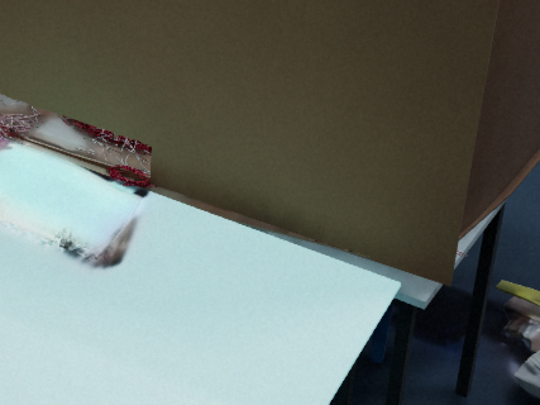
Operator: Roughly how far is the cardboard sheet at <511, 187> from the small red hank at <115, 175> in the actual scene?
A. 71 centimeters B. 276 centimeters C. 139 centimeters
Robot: A
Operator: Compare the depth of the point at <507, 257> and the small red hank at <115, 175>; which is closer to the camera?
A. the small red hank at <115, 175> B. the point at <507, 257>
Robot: A
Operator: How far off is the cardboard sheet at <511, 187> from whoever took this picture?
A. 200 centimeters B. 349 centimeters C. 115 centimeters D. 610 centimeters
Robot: B
